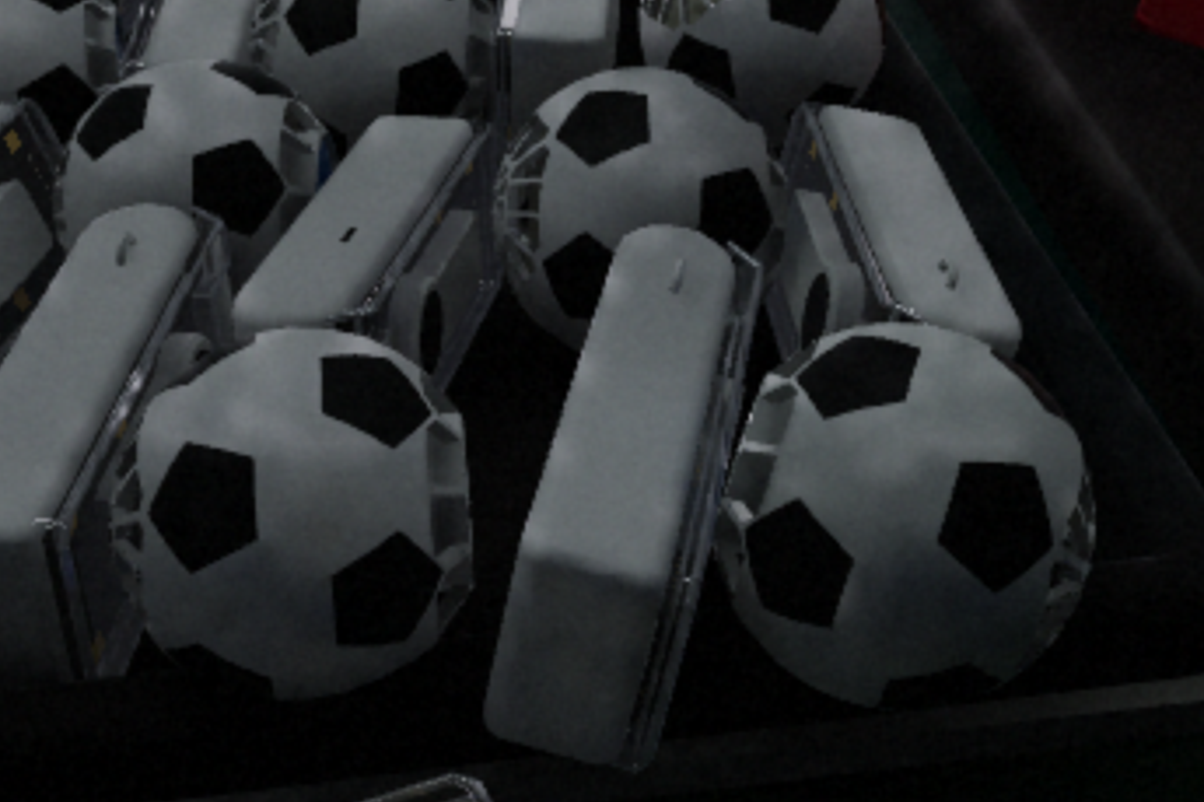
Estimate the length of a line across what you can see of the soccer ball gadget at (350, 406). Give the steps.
Actual size ≈ 5.1 cm
Edge pixels: (162, 388), (461, 418)
Size in the image = √((461 − 162)² + (418 − 388)²) = 301 px
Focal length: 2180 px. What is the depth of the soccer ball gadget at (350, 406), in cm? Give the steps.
Depth = focal length × actual size / size in the image = 2180 × 5.1 / 301 = 36.9 cm
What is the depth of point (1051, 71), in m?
0.60
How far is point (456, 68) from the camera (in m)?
0.54
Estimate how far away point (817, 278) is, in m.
0.44
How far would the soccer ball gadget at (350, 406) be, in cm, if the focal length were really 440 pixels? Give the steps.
Depth = focal length × actual size / size in the image = 440 × 5.1 / 301 = 7.5 cm
